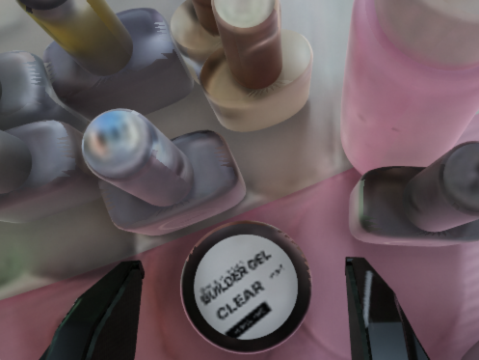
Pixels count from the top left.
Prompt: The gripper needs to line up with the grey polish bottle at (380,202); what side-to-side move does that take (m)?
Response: 0.036 meters to the right

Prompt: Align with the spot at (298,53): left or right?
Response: Right

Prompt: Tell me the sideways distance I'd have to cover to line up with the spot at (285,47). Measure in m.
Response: 0.010 meters to the right

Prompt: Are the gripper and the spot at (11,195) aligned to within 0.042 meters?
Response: No

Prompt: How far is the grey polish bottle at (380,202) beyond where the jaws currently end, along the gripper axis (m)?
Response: About 0.018 meters

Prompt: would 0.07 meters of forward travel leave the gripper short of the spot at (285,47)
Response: No

